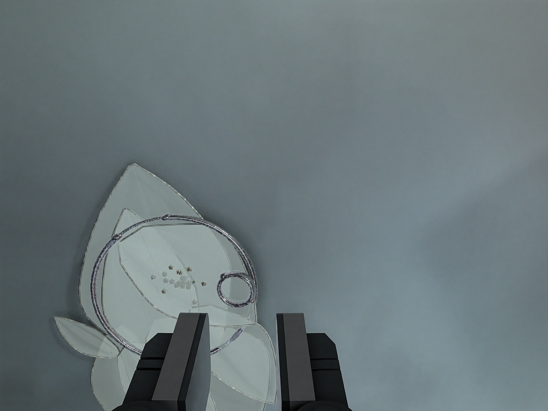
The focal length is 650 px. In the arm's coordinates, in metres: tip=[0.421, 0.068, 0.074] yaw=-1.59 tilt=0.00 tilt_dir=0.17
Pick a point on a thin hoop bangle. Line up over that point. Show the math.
Thin hoop bangle: at (99, 313)
Where the gripper would land: (248, 280)
Gap right in the image ≈ -0.046 m
Gap up in the image ≈ -0.011 m
Image right, in the arm's axes = (cos(yaw), sin(yaw)) = (cos(-1.59), sin(-1.59)) = (-0.019, -1.000)
Image up, in the arm's axes = (-sin(yaw), cos(yaw)) = (1.000, -0.019)
Move = gap right × image right + gap up × image up = -0.046 × (-0.019, -1.000) + (-0.011) × (1.000, -0.019) = (-0.010, 0.046) m
New position = tip + move = (0.421, 0.068) + (-0.010, 0.046) = (0.411, 0.114) m
Distance to move = √((-0.010)² + 0.046²) = 0.047 m
Lined up already (within 0.02 m)? 0.047 ≥ 0.02, so no
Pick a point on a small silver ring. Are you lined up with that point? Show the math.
Small silver ring: at (247, 302)
Where the gripper would land: (248, 280)
Gap right in the image ≈ 0.000 m
Gap up in the image ≈ -0.007 m
Image right, in the arm's axes = (cos(yaw), sin(yaw)) = (cos(-1.59), sin(-1.59)) = (-0.019, -1.000)
Image up, in the arm's axes = (-sin(yaw), cos(yaw)) = (1.000, -0.019)
Move = gap right × image right + gap up × image up = 0.000 × (-0.019, -1.000) + (-0.007) × (1.000, -0.019) = (-0.007, 0.000) m
New position = tip + move = (0.421, 0.068) + (-0.007, 0.000) = (0.414, 0.068) m
Distance to move = √((-0.007)² + 0.000²) = 0.007 m
Lined up (within 0.02 m)? 0.007 < 0.02, so yes
